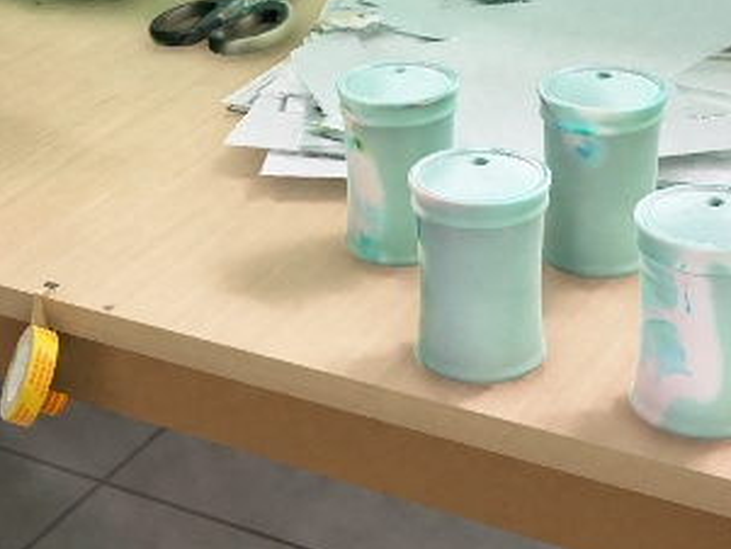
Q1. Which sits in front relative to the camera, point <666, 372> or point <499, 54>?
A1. point <666, 372>

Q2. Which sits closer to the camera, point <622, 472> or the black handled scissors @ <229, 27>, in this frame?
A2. point <622, 472>

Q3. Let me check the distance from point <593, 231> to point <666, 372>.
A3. 116 millimetres

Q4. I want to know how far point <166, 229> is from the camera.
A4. 793 millimetres

